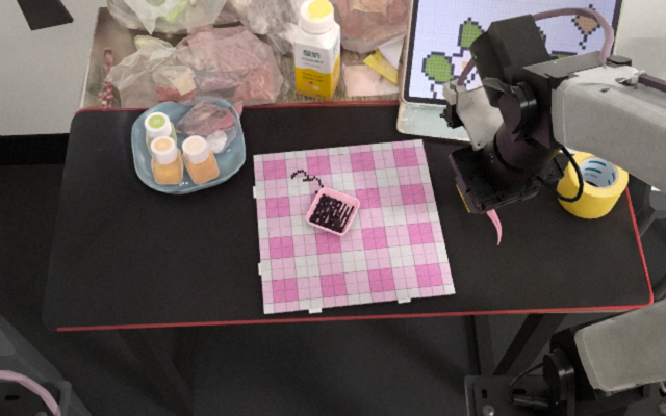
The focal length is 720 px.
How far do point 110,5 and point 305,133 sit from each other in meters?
0.349

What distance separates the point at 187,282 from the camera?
2.662 ft

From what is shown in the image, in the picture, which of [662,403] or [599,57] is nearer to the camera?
[599,57]

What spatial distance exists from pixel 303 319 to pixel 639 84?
432 mm

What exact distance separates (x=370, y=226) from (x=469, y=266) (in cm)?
12.2

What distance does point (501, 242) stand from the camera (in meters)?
0.836

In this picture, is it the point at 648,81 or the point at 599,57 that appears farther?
the point at 599,57

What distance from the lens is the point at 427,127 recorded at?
3.004 feet

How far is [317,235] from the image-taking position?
83.7 centimetres

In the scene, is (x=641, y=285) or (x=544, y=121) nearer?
(x=544, y=121)

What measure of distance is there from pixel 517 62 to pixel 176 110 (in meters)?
0.459

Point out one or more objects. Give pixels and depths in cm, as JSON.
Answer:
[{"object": "yogurt container", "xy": [314, 50], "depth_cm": 87.2}, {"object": "pink square bead tray", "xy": [351, 201], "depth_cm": 85.3}]

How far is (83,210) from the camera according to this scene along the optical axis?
86.0 centimetres

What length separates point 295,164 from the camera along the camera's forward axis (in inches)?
34.96

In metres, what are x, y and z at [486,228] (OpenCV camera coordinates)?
(0.179, 0.024, 0.846)

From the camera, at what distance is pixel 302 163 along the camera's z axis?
889 millimetres

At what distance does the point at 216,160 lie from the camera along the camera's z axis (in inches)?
35.12

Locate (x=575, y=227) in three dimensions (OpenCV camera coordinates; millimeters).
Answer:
(284, 23, 847)
